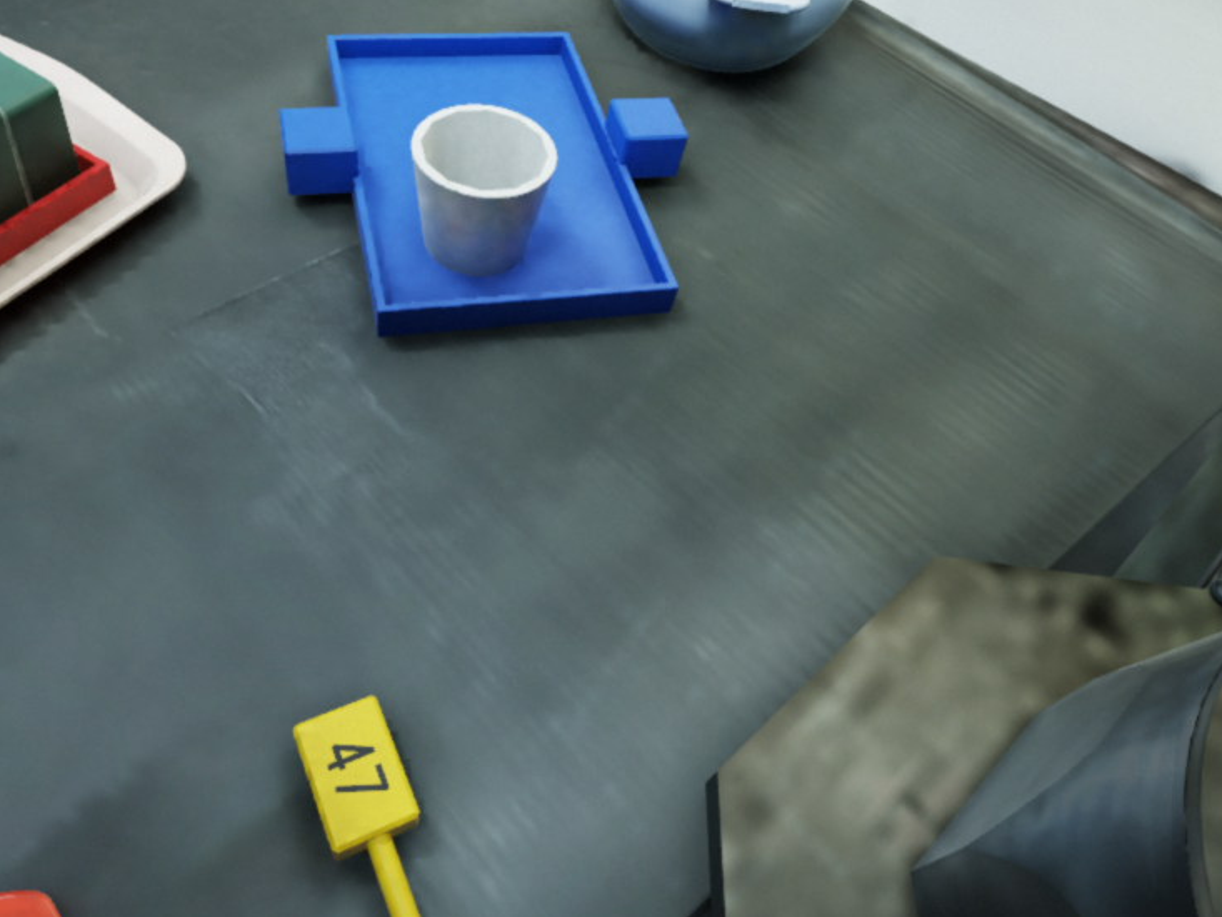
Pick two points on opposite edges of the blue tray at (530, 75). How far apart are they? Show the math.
True span: about 12.3 cm
Edges: (288, 187), (631, 179)
Apparent span = sqrt((631 - 288)^2 + (187 - 179)^2) = 343 px
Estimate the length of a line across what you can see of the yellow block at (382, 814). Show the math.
True span: about 2.0 cm
Edges: (325, 834), (416, 804)
Apparent span = sqrt((416 - 325)^2 + (834 - 804)^2) = 96 px
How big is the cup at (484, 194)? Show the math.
True span: about 5.5 cm
Edges: (484, 105), (484, 276)
Apparent span = 276 - 105 = 171 px
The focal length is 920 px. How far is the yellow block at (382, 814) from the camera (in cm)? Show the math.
Distance = focal length * true span / apparent span = 920 * 2.0 / 96 = 19.2 cm
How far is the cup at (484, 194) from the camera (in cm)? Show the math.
Distance = focal length * true span / apparent span = 920 * 5.5 / 171 = 29.6 cm
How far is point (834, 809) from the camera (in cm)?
19.2
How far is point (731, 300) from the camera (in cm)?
32.5
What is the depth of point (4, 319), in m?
0.281
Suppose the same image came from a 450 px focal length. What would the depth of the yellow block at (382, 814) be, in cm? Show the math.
Distance = focal length * true span / apparent span = 450 * 2.0 / 96 = 9.4 cm
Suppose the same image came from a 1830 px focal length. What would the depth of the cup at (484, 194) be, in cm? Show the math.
Distance = focal length * true span / apparent span = 1830 * 5.5 / 171 = 58.9 cm
